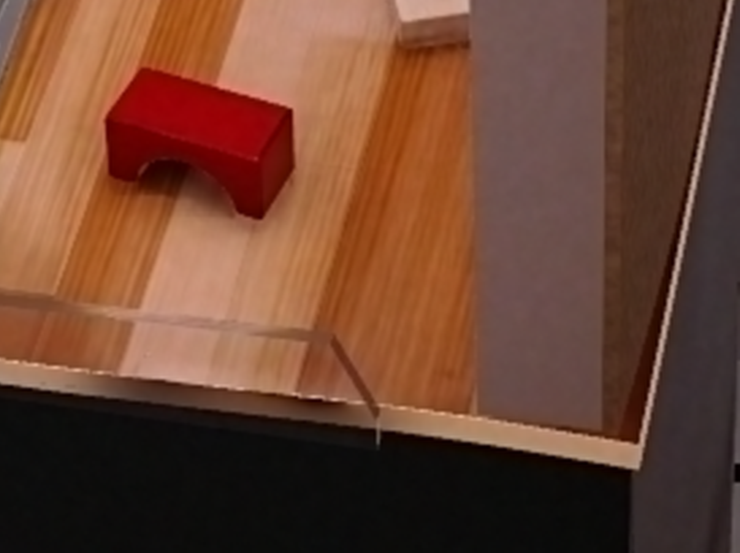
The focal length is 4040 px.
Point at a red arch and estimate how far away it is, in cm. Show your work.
Pixel: (145, 109)
Edges: (106, 114), (295, 169)
Apparent size = sqrt((295 - 106)^2 + (169 - 114)^2) = 197 px
Real size ≈ 7.1 cm
Depth = focal length * real size / apparent size = 4040 * 7.1 / 197 = 145.6 cm
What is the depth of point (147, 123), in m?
1.424
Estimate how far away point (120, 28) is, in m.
1.511
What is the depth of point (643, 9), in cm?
125.6
